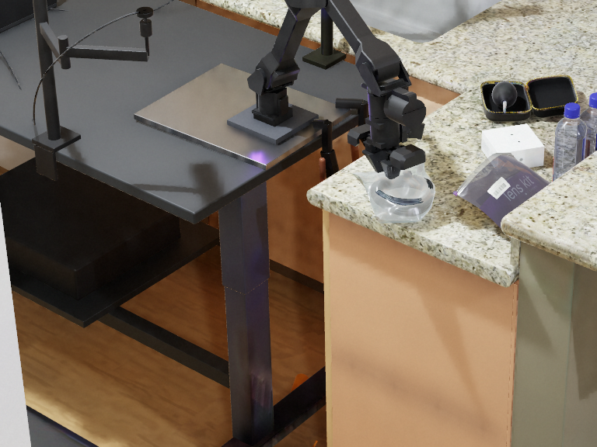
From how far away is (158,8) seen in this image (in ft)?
14.662

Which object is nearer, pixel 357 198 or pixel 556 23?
pixel 357 198

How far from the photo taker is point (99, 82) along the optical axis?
13.687ft

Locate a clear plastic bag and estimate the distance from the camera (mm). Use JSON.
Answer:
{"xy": [402, 190], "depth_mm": 3592}

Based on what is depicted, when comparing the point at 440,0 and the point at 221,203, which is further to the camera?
the point at 440,0

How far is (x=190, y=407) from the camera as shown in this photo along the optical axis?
4.483m

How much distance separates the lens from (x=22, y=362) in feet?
15.283

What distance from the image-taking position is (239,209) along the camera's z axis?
384.5cm

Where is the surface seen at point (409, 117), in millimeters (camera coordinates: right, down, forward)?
(210, -201, 3477)

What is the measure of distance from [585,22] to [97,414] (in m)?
1.502

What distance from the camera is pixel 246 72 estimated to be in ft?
13.656

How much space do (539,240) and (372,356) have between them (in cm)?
62.6

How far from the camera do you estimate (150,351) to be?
184.44 inches

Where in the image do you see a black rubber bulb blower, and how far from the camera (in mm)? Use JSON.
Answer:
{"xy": [500, 91], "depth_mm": 3922}

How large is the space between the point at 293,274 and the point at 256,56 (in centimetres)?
85.1

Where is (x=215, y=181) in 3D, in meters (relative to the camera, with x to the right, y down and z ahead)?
(-0.171, -0.086, 3.788)

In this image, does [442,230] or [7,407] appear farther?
[442,230]

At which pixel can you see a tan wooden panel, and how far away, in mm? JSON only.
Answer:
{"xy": [326, 271], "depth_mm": 3812}

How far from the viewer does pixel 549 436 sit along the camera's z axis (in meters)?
3.580

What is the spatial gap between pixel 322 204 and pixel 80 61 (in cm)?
86.3
